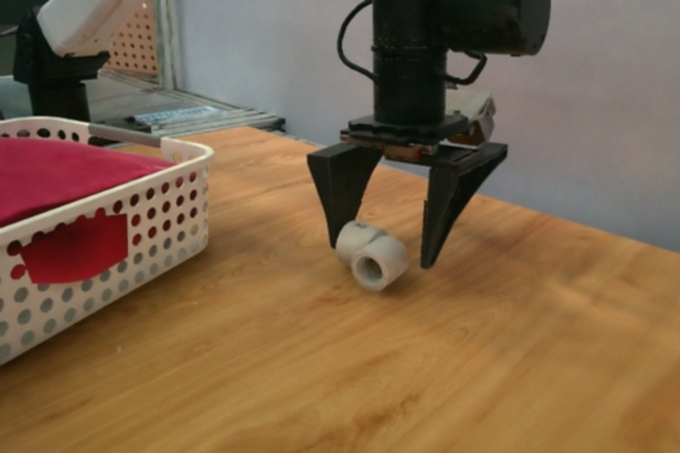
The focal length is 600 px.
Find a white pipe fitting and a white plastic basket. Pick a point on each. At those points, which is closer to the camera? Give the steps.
White pipe fitting: pixel (374, 271), depth: about 46.3 cm
White plastic basket: pixel (48, 322), depth: about 38.6 cm
Depths: 38.6 < 46.3
Closer to the camera: white plastic basket
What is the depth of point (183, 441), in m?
0.301
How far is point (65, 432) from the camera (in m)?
0.302
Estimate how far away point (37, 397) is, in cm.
32.4
